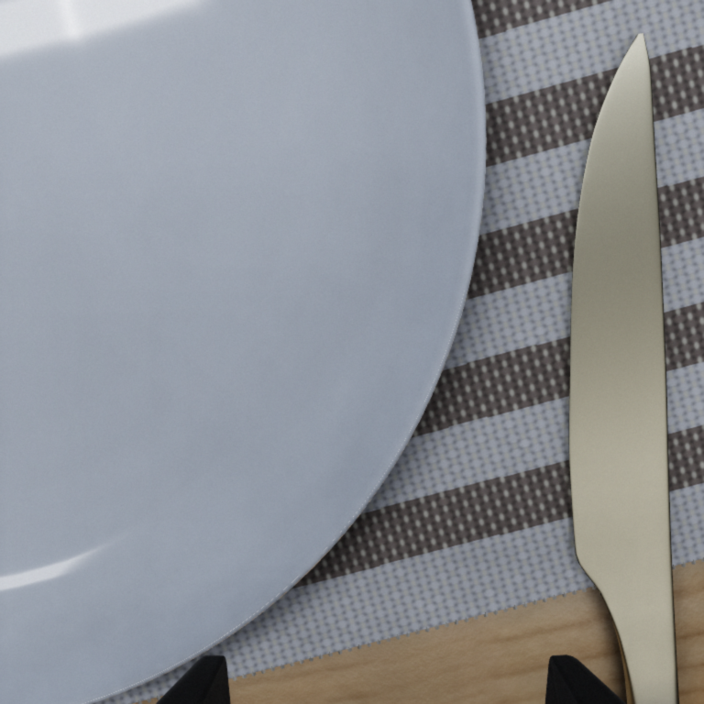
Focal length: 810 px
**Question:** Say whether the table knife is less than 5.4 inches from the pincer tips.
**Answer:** yes

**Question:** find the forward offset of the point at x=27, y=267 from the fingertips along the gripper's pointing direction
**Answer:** approx. 2.5 inches

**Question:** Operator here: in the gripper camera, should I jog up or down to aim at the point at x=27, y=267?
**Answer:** up

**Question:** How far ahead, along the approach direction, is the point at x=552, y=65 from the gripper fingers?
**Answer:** approx. 3.0 inches

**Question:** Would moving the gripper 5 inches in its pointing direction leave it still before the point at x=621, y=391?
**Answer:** no

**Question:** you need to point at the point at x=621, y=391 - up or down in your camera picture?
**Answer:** up

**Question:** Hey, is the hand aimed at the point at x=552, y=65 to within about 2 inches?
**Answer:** no

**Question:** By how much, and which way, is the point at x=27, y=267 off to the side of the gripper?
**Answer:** left 2.6 inches

